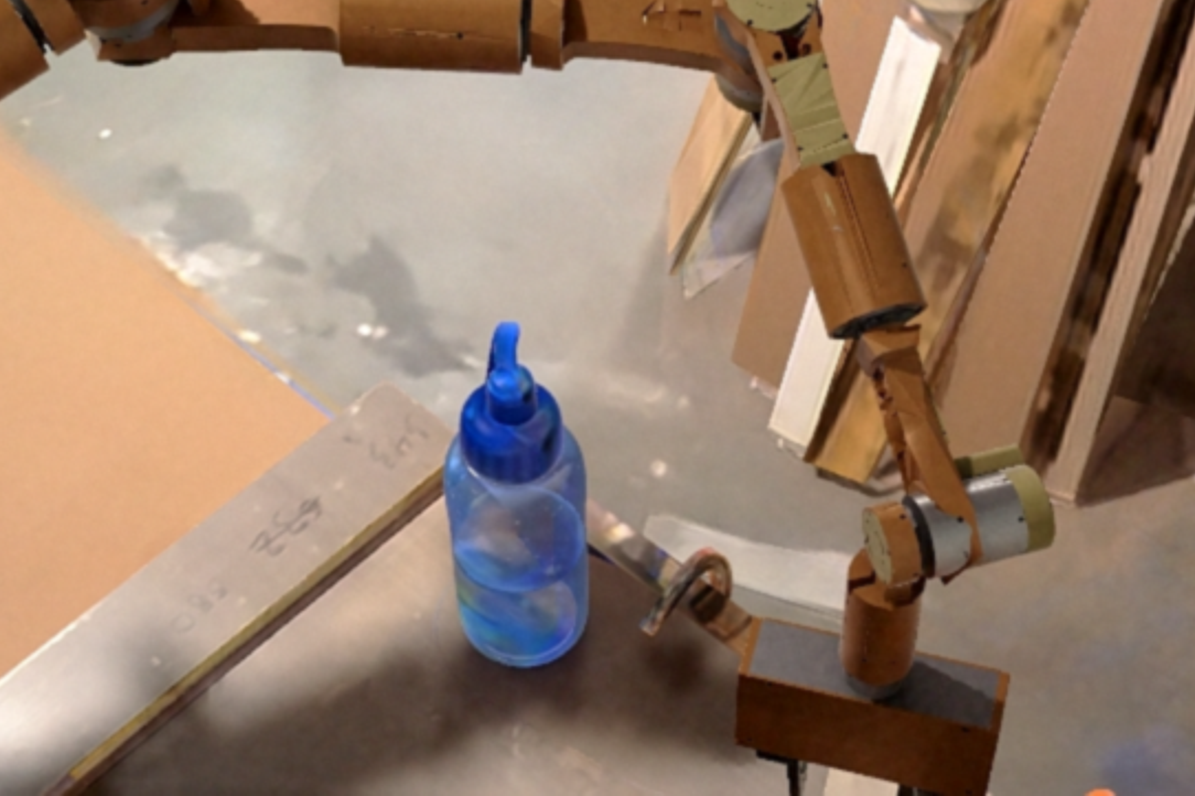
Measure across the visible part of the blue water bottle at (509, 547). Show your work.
True size: about 9.1 cm
Edges: (452, 552), (586, 541)
Apparent size = sqrt((586 - 452)^2 + (552 - 541)^2) = 134 px
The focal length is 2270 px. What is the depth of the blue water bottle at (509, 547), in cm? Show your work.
Depth = focal length * true size / apparent size = 2270 * 9.1 / 134 = 154.2 cm
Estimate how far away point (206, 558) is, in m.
1.665
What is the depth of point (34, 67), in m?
1.367
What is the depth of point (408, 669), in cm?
160.8
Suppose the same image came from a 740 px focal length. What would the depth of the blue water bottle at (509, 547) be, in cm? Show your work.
Depth = focal length * true size / apparent size = 740 * 9.1 / 134 = 50.3 cm
